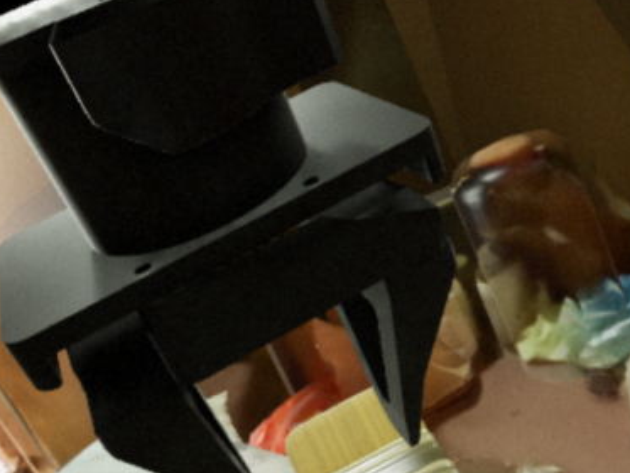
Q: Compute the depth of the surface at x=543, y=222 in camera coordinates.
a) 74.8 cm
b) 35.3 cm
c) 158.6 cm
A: c) 158.6 cm
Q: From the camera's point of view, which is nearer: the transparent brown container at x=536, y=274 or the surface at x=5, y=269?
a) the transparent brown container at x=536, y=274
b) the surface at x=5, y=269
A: b) the surface at x=5, y=269
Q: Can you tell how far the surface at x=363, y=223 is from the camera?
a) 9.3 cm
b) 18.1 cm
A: b) 18.1 cm
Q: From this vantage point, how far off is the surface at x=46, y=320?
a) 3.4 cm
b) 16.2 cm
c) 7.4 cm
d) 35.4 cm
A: b) 16.2 cm
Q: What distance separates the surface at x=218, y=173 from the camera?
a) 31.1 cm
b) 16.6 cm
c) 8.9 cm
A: b) 16.6 cm
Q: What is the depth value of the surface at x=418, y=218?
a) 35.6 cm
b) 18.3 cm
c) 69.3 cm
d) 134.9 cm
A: b) 18.3 cm
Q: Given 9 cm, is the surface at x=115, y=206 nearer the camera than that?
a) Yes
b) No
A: b) No
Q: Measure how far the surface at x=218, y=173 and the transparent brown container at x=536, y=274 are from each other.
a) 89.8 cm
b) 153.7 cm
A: b) 153.7 cm
